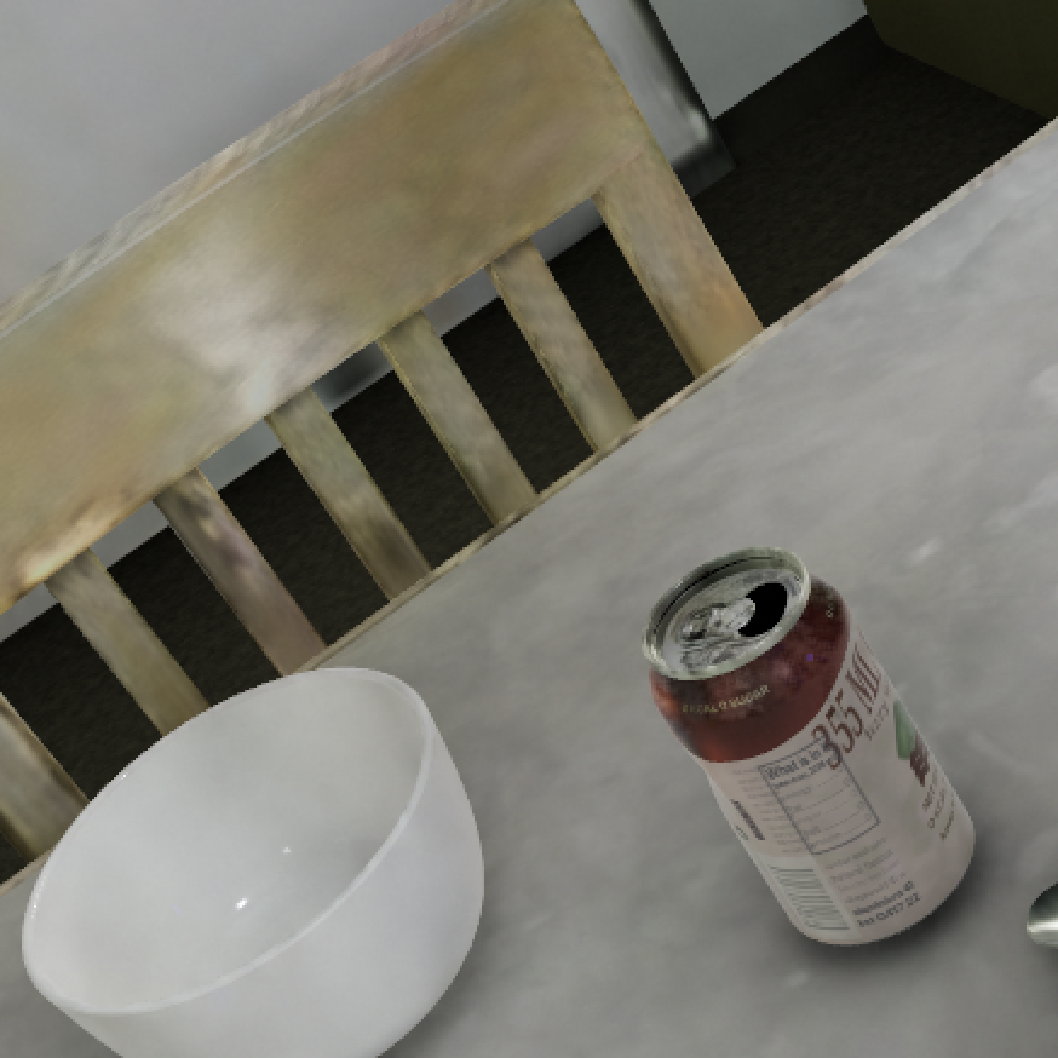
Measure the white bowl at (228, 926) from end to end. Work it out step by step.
Real size: about 14.3 cm
Endpoints: (116, 1050), (438, 728)
Size in pixels = sqrt((438 - 116)^2 + (1050 - 728)^2) = 455 px
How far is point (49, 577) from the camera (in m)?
1.198
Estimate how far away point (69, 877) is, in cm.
95.5
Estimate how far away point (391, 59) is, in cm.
122.3
